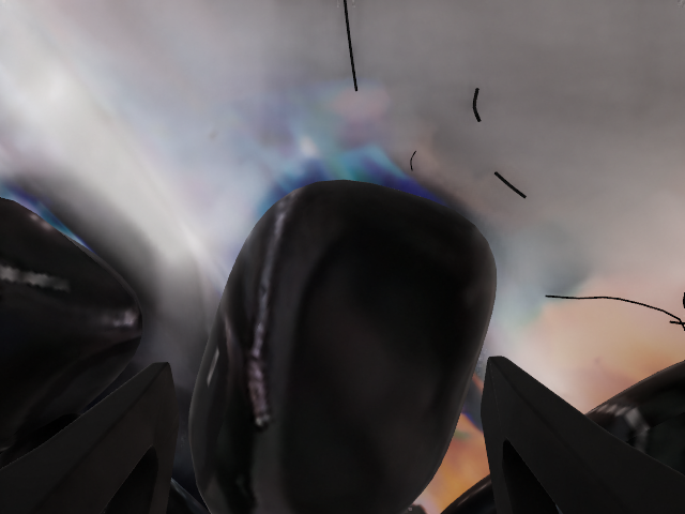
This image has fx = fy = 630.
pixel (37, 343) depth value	7.1in.
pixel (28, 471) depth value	2.8in.
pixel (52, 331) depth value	7.1in.
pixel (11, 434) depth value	7.8in.
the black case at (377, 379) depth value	7.0in.
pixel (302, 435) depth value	7.3in.
